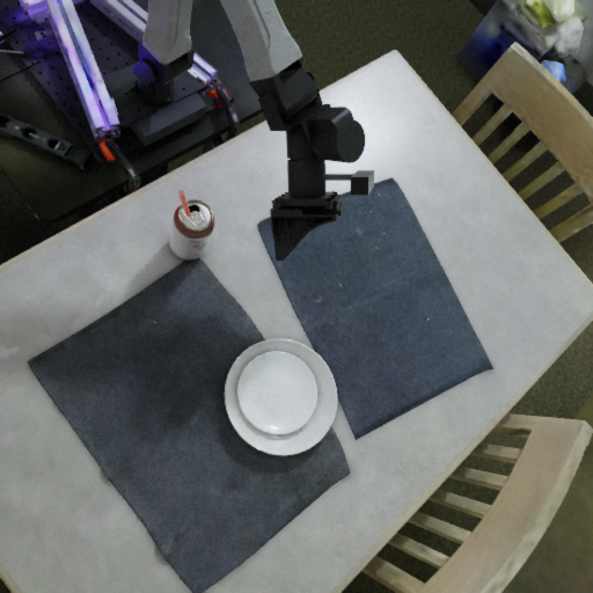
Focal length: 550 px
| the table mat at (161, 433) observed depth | 87.4 centimetres |
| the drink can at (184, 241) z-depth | 89.8 centimetres |
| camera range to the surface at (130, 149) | 101.9 centimetres |
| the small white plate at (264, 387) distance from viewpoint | 93.2 centimetres |
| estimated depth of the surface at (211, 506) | 86.2 centimetres |
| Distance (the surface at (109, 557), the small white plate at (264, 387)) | 34.1 centimetres |
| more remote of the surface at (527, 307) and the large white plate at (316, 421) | the surface at (527, 307) |
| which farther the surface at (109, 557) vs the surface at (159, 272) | the surface at (159, 272) |
